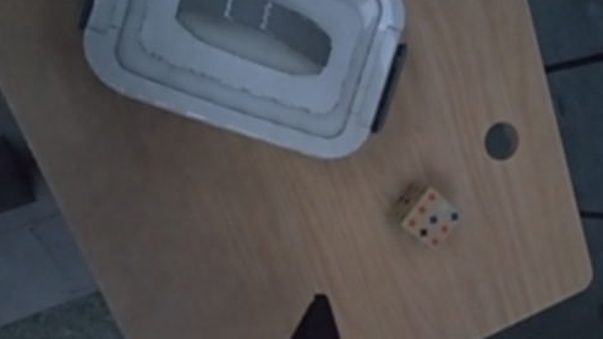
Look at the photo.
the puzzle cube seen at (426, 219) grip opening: 7.4 cm.
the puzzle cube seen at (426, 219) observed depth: 51.7 cm.
